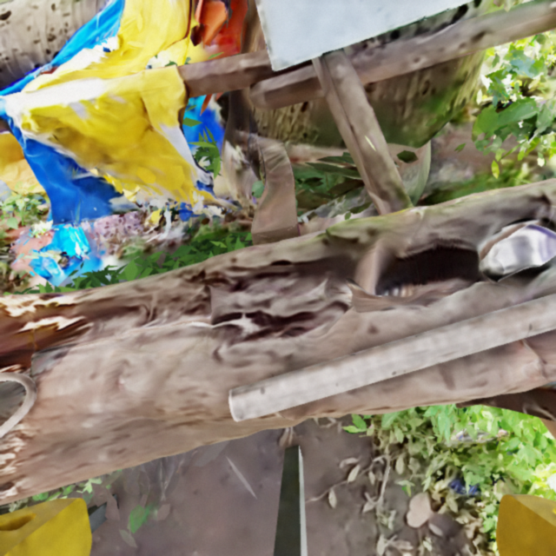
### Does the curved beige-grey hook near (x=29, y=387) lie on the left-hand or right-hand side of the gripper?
left

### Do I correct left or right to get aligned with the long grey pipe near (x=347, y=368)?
right

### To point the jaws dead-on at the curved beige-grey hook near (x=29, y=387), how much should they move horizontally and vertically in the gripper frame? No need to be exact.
left: 23 cm, down: 11 cm

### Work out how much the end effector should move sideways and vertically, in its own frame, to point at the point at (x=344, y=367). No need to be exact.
right: 5 cm, down: 8 cm

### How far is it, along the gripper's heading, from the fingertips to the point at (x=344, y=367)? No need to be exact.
22 cm

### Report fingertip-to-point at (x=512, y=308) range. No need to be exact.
30 cm

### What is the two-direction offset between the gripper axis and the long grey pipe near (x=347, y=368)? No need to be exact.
right: 5 cm, down: 8 cm

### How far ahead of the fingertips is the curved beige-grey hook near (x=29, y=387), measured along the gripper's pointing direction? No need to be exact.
24 cm

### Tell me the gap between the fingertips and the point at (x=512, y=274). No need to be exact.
35 cm

